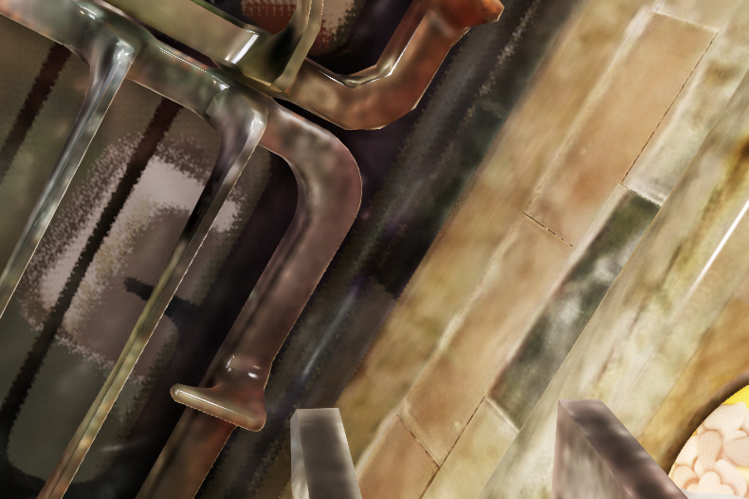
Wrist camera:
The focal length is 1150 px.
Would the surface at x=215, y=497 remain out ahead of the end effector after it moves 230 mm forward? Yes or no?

Yes

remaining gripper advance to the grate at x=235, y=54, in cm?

24.9 cm

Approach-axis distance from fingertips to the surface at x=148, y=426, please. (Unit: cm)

29.0 cm

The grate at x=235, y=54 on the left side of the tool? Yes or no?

Yes

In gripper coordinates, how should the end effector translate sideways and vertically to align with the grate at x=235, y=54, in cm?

2.4 cm left / 4.0 cm up

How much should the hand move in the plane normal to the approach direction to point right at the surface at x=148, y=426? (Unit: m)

0.061 m left / 0.115 m down

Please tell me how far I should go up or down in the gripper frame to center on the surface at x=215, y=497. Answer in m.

0.153 m down

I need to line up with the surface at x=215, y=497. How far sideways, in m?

0.033 m left

